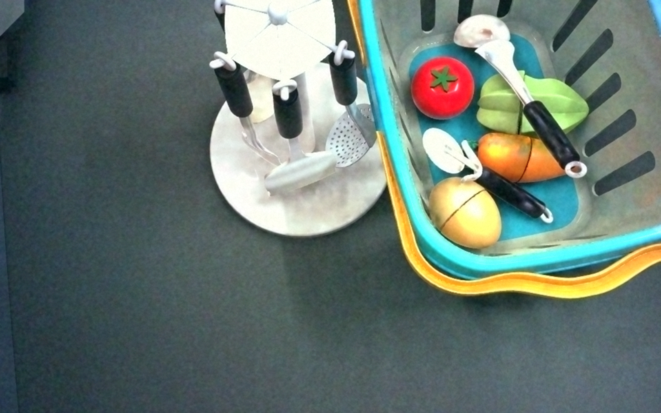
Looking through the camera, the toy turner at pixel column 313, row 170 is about 515 mm away.
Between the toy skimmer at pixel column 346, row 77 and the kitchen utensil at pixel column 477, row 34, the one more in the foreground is the toy skimmer.
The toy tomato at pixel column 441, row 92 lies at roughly 564 mm from the camera.
